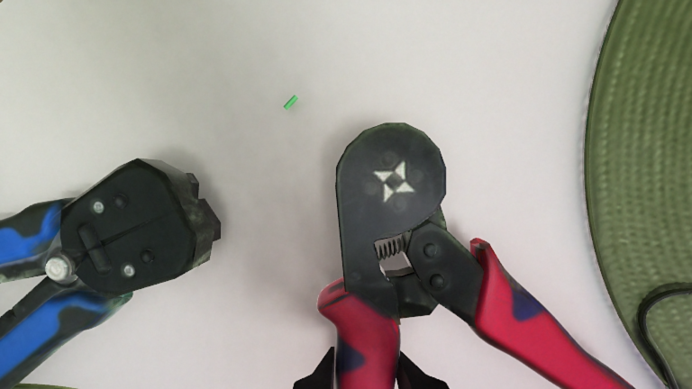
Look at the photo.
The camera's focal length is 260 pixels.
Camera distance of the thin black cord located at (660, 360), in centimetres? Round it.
13

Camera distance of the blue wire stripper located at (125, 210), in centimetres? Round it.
10

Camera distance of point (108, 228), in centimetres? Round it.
11

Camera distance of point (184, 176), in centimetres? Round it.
11

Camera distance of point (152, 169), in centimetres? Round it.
10

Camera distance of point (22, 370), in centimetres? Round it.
12

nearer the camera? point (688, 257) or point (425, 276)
point (425, 276)

